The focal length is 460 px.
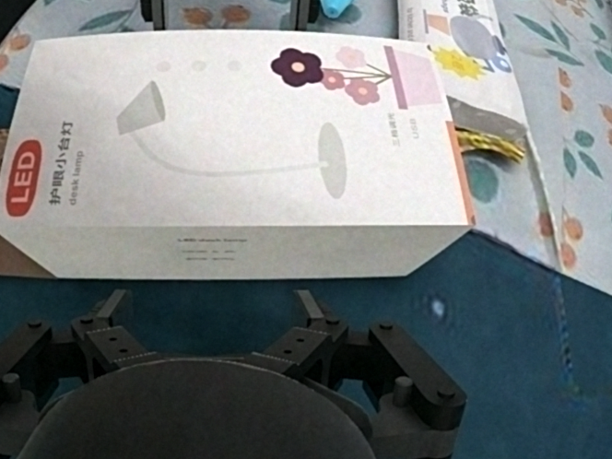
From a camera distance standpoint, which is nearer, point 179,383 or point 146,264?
point 179,383

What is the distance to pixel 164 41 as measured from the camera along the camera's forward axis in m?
0.19

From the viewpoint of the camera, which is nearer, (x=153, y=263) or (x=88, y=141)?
(x=88, y=141)

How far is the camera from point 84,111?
0.563 feet

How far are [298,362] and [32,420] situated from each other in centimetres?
7.2

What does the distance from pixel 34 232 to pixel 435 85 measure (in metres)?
0.19

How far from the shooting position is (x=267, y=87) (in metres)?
0.19

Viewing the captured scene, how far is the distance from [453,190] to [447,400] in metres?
0.10

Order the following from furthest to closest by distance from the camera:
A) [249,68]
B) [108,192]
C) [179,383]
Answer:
[249,68]
[108,192]
[179,383]

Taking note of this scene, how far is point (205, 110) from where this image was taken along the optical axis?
7.12 inches

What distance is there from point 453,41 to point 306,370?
269 mm

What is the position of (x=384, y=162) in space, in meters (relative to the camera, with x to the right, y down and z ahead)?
(0.033, -0.027, 0.186)

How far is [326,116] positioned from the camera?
18.9 cm

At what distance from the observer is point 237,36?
0.20 m

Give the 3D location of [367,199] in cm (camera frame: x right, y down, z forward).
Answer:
(2.4, -1.2, 17.9)

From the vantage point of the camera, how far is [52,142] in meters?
0.16

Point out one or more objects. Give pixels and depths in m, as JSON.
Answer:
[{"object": "white box", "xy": [337, 136], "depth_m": 0.187}]

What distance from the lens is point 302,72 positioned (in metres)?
0.20
